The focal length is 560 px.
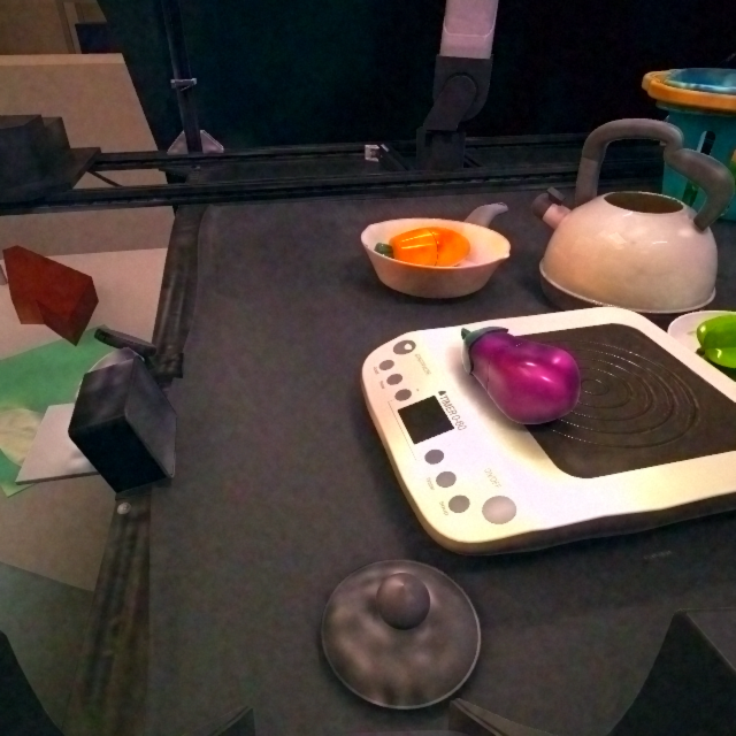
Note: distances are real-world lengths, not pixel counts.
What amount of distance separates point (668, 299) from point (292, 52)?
60.9cm

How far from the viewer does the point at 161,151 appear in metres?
0.783

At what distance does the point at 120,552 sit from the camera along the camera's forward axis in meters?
0.244

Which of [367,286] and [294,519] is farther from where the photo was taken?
[367,286]

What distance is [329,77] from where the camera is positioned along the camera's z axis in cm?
79.1

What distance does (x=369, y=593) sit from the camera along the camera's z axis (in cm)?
21.1

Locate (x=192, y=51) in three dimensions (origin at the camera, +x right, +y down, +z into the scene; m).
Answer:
(-0.229, -0.414, 0.737)

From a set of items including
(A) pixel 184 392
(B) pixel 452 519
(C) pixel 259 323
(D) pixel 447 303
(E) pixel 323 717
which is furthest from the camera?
(D) pixel 447 303

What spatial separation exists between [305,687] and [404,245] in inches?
13.11

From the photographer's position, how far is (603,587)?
22.9 centimetres

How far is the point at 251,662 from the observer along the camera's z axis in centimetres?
20.3

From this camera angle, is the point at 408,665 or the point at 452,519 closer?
the point at 408,665

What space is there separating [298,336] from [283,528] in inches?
6.74

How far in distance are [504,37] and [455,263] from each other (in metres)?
0.517

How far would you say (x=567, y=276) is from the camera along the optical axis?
0.412m

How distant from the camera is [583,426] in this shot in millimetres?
262

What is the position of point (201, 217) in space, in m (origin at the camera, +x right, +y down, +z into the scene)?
(-0.179, -0.162, 0.609)
